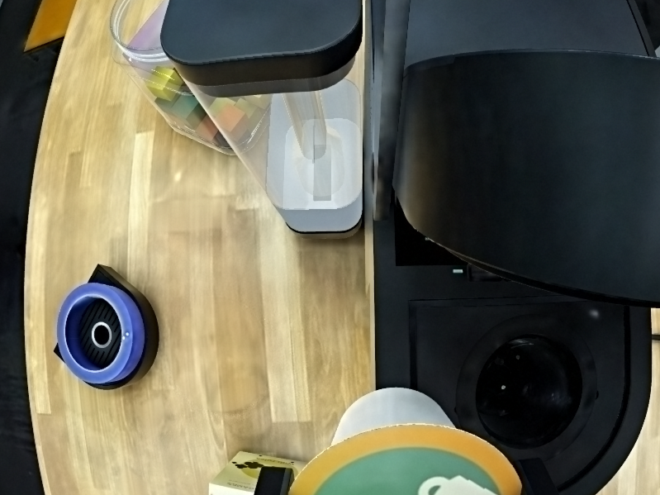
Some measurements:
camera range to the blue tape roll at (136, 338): 15.0 inches
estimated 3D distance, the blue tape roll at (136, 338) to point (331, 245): 8.7 inches
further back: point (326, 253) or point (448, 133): Point (326, 253)
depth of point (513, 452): 5.4 inches
